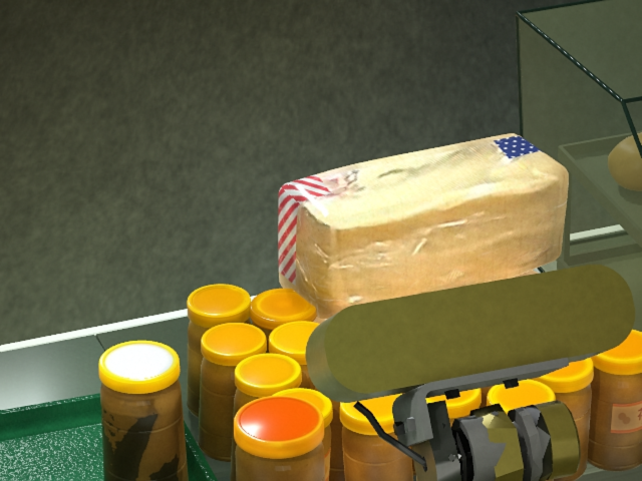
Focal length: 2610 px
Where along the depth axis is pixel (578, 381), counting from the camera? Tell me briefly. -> 2.25 meters, roughly.
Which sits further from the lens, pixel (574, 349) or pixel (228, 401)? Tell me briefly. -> Pixel (228, 401) is the more distant one.
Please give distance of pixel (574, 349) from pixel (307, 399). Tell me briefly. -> It comes to 0.99 meters.
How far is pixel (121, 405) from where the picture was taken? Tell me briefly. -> 2.23 meters or so.
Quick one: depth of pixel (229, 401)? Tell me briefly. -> 2.31 meters or so.
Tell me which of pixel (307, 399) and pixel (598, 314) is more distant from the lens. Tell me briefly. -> pixel (307, 399)
